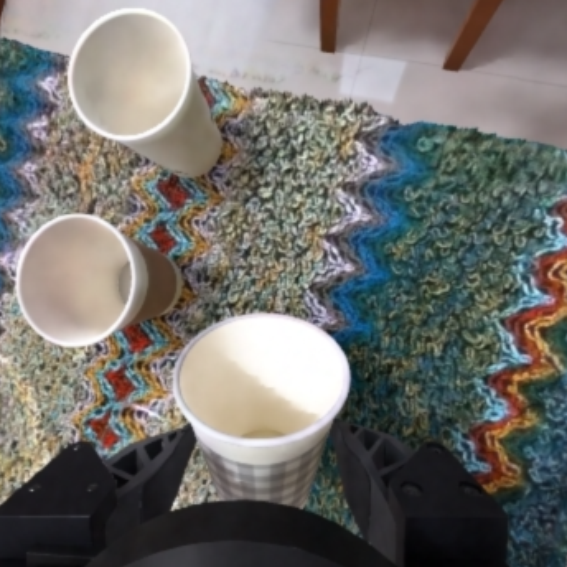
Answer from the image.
[request] how much further does the gripper need to advance to be level with the white paper cup seen at (144, 56)
Answer in inches. Number only.
[reply] 2.1
[request] Given the wrist camera frame, should the end effector be moved up or down to point directly at the white paper cup seen at (144, 56)?
[reply] up
[request] Compared with the jaws, is the white paper cup seen at (144, 56) on the left or the right?
[reply] left
